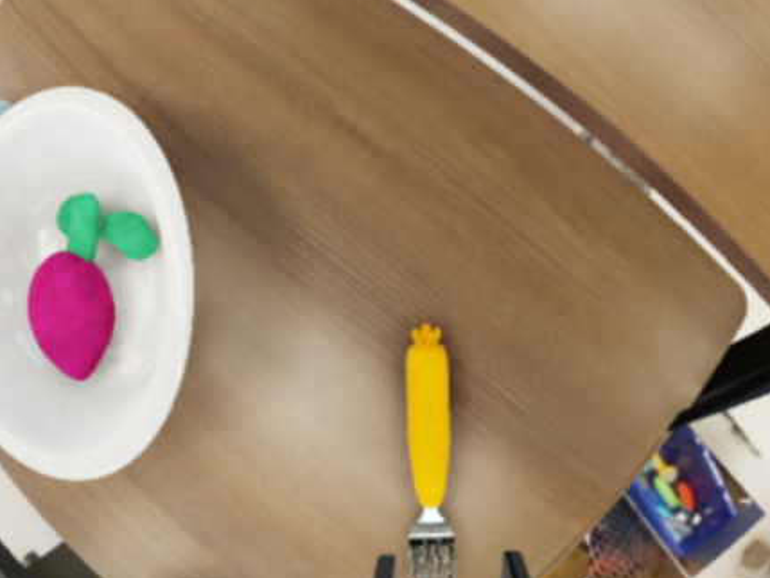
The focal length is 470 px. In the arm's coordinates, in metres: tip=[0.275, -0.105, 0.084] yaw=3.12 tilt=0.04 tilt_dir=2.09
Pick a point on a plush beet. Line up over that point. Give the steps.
Plush beet: pixel (72, 297)
Where the gripper would land: (439, 482)
Error right in the image ≈ -0.199 m
Error up in the image ≈ 0.095 m
Image right, in the arm's axes = (cos(yaw), sin(yaw)) = (cos(3.12), sin(3.12)) = (-1.000, 0.022)
Image up, in the arm's axes = (-sin(yaw), cos(yaw)) = (-0.022, -1.000)
Move = error right × image right + error up × image up = -0.199 × (-1.000, 0.022) + 0.095 × (-0.022, -1.000) = (0.197, -0.099) m
New position = tip + move = (0.275, -0.105) + (0.197, -0.099) = (0.472, -0.204) m
Distance to move = √(0.197² + (-0.099)²) = 0.220 m
Lined up already (within 0.02 m)? 0.220 ≥ 0.02, so no
